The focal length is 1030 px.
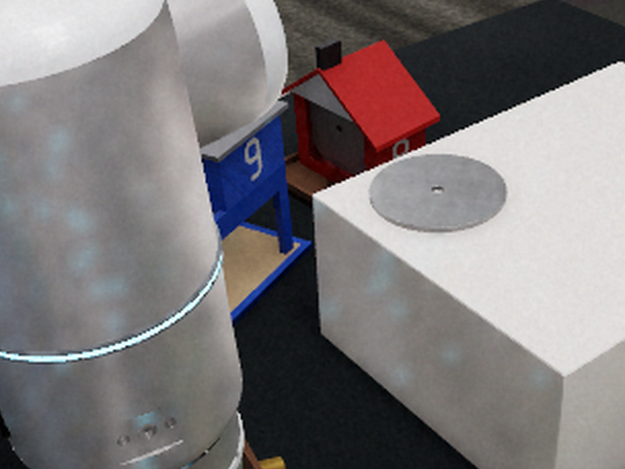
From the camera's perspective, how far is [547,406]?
0.67 meters

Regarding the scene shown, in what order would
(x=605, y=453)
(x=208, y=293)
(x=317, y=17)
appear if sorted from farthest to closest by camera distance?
1. (x=317, y=17)
2. (x=605, y=453)
3. (x=208, y=293)

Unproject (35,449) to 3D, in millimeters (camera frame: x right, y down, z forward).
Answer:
(-104, 81, 396)

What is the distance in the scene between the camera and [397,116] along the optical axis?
3.345 feet

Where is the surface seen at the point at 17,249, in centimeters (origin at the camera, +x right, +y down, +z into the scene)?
(-9.2, 0.5, 33.1)

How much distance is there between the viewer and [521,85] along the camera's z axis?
1.28 m

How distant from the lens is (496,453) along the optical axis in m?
0.74

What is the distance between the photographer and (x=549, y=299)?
2.302 feet

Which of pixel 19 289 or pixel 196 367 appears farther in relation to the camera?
pixel 196 367

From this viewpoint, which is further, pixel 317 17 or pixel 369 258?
pixel 317 17

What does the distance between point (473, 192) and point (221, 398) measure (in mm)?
444

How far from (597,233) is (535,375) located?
15.1 centimetres

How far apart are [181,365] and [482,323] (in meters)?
0.35

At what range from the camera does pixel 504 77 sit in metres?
1.30

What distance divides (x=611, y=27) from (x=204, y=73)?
105.8 cm

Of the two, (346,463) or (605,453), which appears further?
(346,463)

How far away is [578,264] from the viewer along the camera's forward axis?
73.2cm

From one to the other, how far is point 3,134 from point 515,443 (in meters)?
0.50

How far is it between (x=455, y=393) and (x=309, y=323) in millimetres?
205

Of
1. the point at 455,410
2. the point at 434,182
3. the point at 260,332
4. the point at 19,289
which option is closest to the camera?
the point at 19,289

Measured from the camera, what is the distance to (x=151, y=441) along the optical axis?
1.289 ft

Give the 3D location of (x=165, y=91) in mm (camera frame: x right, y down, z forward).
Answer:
(-47, -46, 335)

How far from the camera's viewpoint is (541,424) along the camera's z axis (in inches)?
26.70
